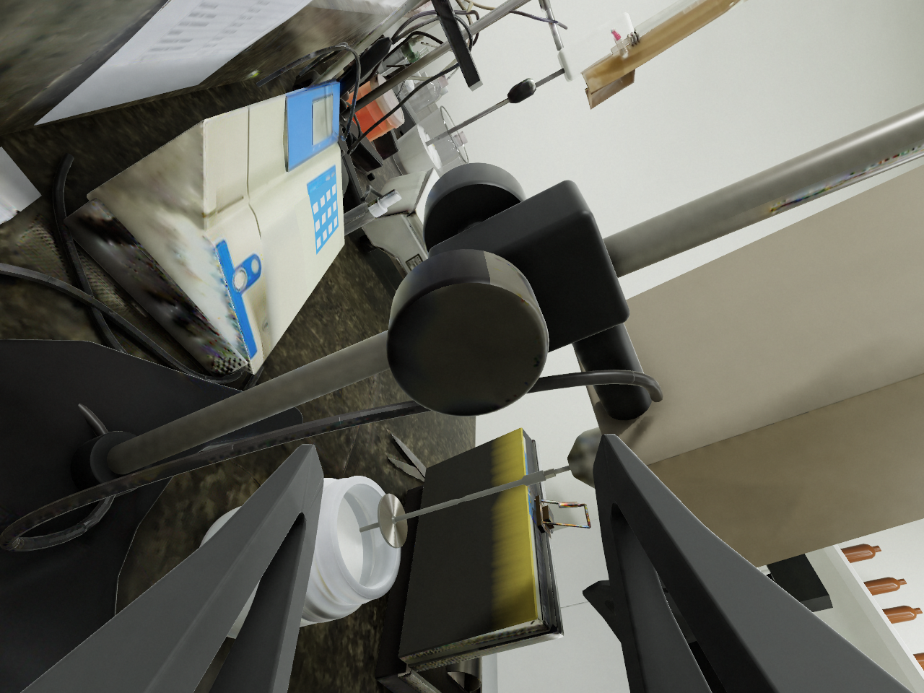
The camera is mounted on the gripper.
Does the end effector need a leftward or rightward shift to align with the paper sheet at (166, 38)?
Left

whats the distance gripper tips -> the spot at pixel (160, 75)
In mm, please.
399 mm

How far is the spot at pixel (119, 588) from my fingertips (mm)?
261 mm

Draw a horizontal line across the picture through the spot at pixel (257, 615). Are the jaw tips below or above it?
Above

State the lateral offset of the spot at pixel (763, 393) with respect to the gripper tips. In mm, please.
Right: 119 mm

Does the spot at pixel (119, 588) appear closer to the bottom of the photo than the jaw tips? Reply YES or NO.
YES

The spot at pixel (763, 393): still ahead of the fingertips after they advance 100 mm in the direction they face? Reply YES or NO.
NO

